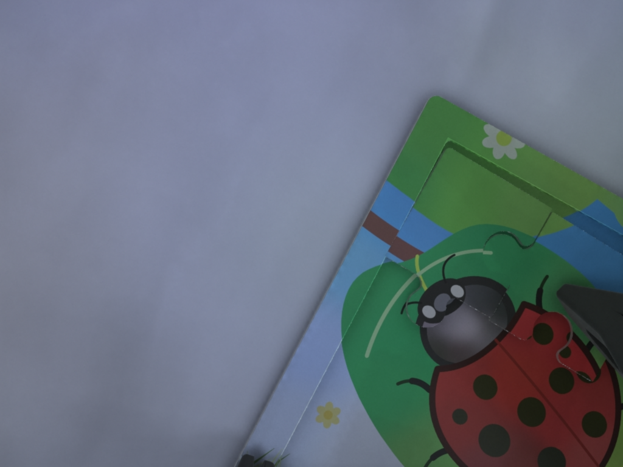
the spot at pixel (549, 106) distance from lens (cm) ... 39.5
the spot at pixel (311, 214) depth (cm) ... 38.5
the spot at pixel (177, 452) → the spot at pixel (586, 154) length (cm) ... 16.8
sensor-to-spot at pixel (237, 405) distance (cm) ... 38.3
distance camera to the spot at pixel (586, 154) (cm) ... 39.6
